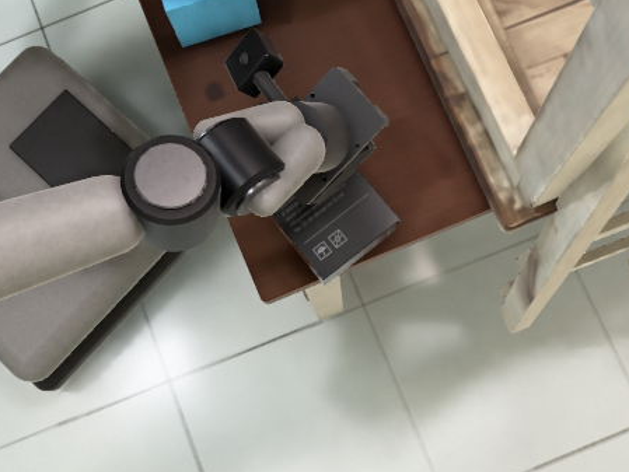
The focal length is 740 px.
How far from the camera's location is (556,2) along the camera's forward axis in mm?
740

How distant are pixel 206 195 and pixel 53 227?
95 mm

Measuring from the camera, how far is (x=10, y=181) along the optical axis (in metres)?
1.350

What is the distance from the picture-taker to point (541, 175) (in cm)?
60.5

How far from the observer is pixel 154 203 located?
464 millimetres

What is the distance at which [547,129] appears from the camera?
1.755 feet

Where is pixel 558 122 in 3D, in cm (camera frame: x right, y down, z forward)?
(16.3, -7.6, 50.3)

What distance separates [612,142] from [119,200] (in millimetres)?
346

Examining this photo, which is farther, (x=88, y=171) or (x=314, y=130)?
(x=88, y=171)

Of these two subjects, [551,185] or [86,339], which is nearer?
[551,185]

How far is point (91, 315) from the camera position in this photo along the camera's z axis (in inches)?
51.53

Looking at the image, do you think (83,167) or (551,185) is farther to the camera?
(83,167)

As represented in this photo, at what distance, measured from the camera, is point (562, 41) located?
73.1 cm

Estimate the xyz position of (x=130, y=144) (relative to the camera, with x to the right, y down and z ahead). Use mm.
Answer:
(-334, -166, 1355)

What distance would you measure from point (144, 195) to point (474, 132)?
1.205 feet

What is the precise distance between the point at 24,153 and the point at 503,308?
0.886 m

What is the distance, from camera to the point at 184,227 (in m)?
0.476
